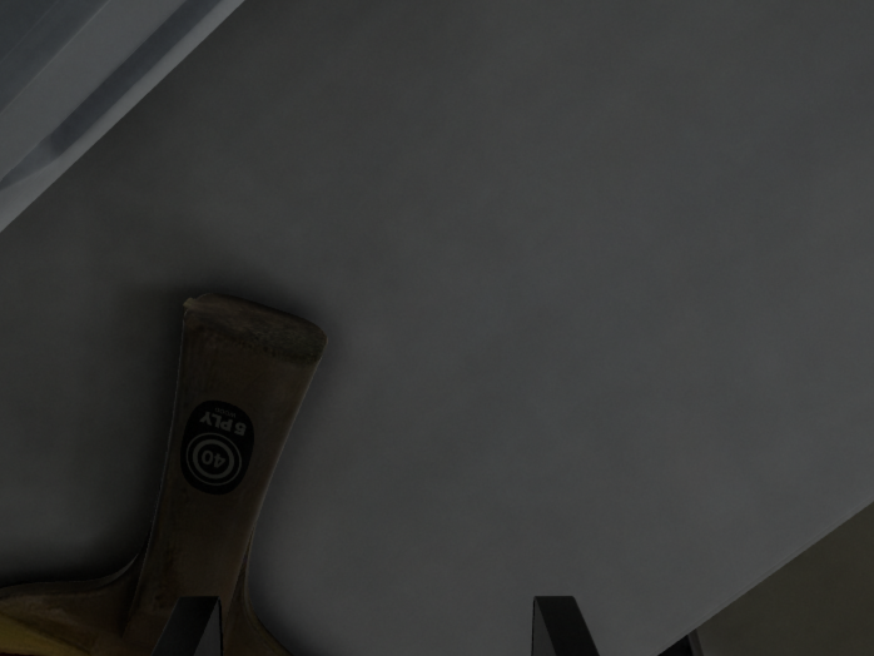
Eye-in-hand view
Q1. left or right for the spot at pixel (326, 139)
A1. I'm going with left.

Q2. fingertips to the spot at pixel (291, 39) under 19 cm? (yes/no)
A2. yes

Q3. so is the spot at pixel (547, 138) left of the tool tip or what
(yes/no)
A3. no

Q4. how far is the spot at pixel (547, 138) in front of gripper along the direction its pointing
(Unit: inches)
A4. Close to 2.0 in.

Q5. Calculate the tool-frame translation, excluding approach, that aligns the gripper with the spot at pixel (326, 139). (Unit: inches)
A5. It's 0.5 in left and 3.6 in up.

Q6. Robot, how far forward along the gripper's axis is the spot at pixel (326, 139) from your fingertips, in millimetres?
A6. 55 mm along the approach axis.

